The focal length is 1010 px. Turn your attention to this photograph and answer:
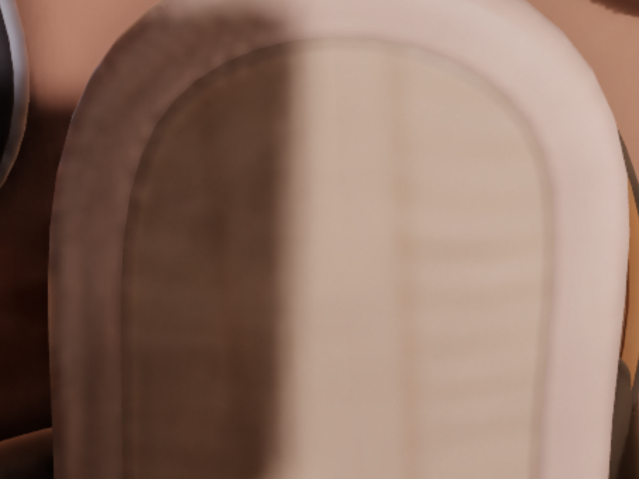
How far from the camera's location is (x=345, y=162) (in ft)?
0.280

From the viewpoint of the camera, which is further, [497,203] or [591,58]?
[591,58]

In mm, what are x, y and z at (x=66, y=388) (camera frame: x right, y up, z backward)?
(-23, -13, -91)

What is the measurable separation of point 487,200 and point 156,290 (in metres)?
0.030

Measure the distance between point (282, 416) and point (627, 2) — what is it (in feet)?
0.257

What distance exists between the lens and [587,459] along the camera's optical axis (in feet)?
0.301

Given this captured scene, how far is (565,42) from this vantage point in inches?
3.28

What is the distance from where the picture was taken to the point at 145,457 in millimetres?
93

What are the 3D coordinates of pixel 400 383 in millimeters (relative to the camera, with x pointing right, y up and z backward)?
(7, -13, -90)

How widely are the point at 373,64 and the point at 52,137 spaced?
5.7 cm

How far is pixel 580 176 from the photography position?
0.085m

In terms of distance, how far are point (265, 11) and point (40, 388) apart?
7.2cm

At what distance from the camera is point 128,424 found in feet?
0.302

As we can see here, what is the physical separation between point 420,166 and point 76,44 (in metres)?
0.056

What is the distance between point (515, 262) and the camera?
0.087 meters

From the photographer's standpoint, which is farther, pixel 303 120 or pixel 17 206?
pixel 17 206

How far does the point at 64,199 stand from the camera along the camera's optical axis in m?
0.087

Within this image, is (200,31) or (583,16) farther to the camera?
(583,16)

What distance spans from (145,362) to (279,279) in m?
0.014

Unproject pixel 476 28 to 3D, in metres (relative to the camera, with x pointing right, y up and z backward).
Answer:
(0.013, 0.017, -0.082)

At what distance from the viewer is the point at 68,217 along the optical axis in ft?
0.286
